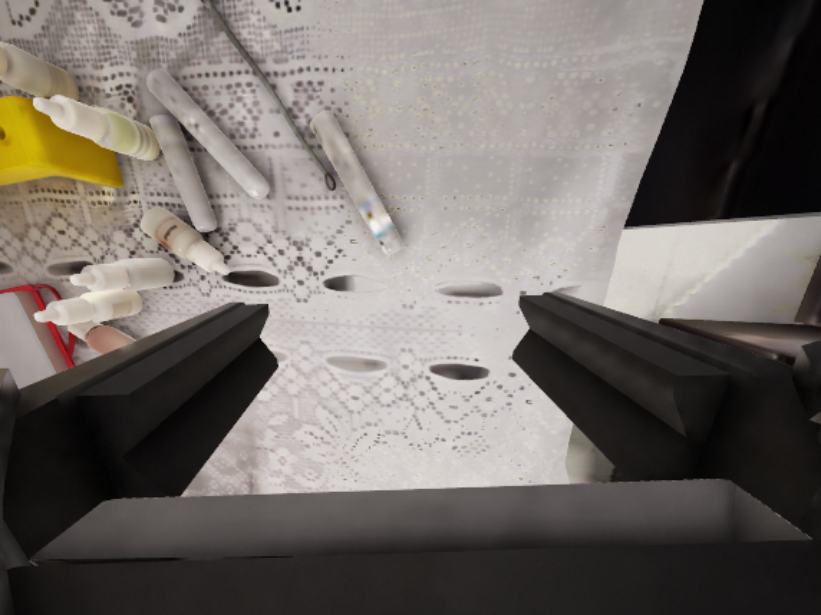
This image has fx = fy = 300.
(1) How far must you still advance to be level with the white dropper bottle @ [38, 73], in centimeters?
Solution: About 14.2 cm.
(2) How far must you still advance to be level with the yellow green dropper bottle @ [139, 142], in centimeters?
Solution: About 13.9 cm.
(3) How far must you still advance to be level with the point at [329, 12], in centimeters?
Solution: About 14.3 cm.
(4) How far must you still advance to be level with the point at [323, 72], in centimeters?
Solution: About 14.2 cm.
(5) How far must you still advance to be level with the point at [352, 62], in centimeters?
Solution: About 14.0 cm.
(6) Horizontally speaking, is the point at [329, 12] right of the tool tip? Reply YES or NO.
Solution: NO.
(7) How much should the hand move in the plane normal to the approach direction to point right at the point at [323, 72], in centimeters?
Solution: Left by 4.3 cm, up by 12.9 cm.
